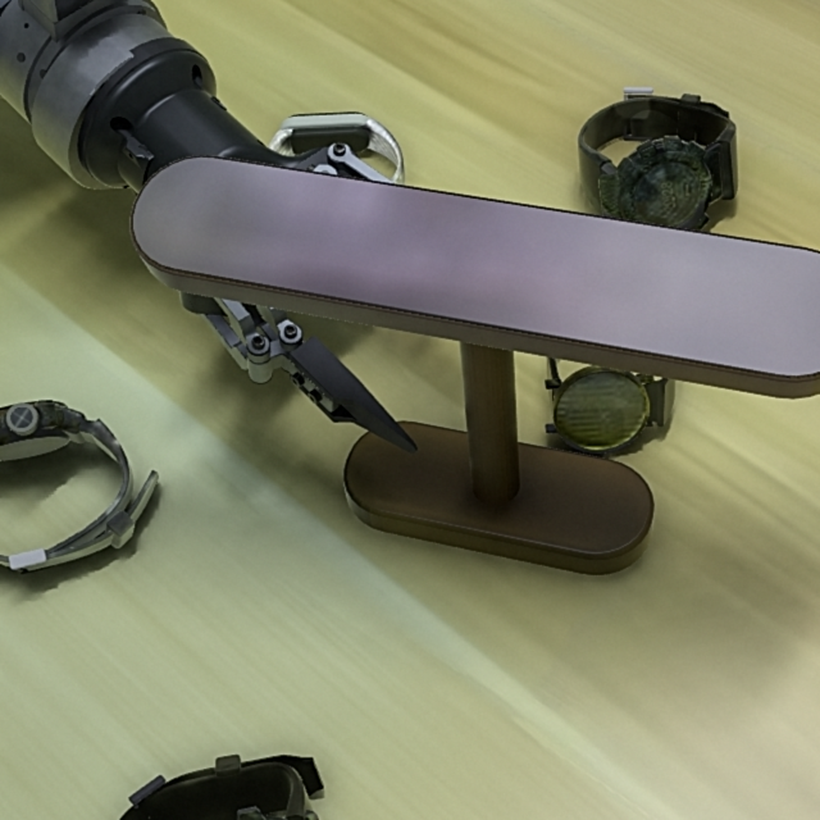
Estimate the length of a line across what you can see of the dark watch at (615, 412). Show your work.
Real size ≈ 4.9 cm
Opposite edges: (549, 401), (665, 422)
Size in the image = √((665 - 549)² + (422 - 401)²) = 118 px
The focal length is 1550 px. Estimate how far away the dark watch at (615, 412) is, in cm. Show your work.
Distance from the camera = focal length · real size / size in the image = 1550 · 4.9 / 118 = 64.4 cm
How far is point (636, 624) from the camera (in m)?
0.59
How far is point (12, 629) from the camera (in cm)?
61.1
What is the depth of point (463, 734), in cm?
56.8
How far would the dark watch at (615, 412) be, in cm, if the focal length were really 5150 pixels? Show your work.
Distance from the camera = focal length · real size / size in the image = 5150 · 4.9 / 118 = 213.9 cm
